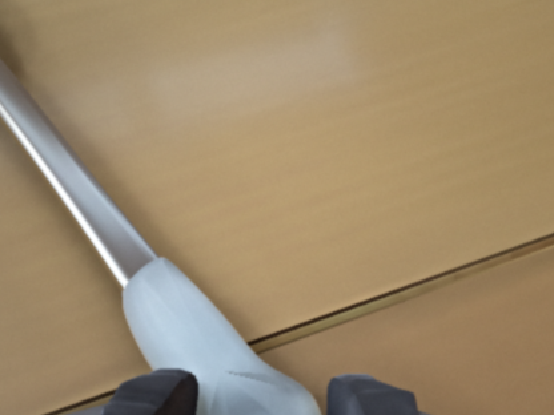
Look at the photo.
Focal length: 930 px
the long spoon @ (224, 399) depth: 11.9 cm
the spot at pixel (271, 370) depth: 12.3 cm
the spot at pixel (203, 378) depth: 12.1 cm
the spot at pixel (177, 289) depth: 12.9 cm
